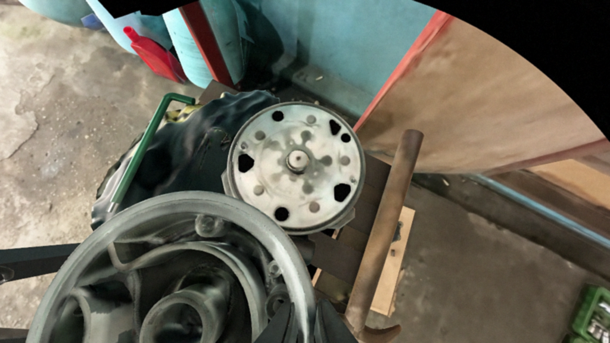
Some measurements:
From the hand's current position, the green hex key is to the left.
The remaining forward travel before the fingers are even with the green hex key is 14 cm.
